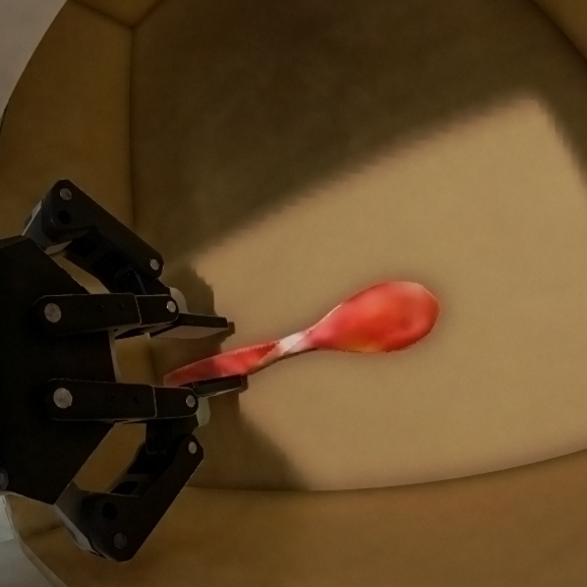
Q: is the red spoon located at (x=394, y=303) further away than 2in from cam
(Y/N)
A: Y.
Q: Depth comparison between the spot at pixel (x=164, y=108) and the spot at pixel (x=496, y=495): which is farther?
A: The spot at pixel (x=164, y=108).
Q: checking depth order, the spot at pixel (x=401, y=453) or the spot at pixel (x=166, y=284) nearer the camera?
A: The spot at pixel (x=401, y=453).
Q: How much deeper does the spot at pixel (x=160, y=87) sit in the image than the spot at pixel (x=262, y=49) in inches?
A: 2.4in.
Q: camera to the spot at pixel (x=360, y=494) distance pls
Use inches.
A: 5.3in.
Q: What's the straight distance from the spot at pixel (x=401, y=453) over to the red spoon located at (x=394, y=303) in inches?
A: 2.5in.
